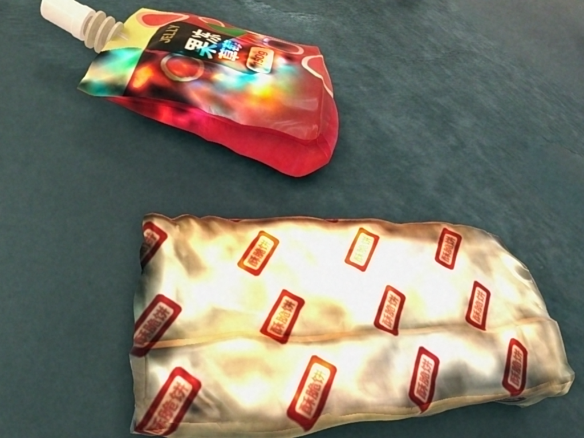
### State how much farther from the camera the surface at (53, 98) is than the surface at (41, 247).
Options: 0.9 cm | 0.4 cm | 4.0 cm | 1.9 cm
4.0 cm

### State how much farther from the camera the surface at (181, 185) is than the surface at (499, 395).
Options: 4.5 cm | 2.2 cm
4.5 cm

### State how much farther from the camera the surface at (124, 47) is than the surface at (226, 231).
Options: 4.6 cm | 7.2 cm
4.6 cm

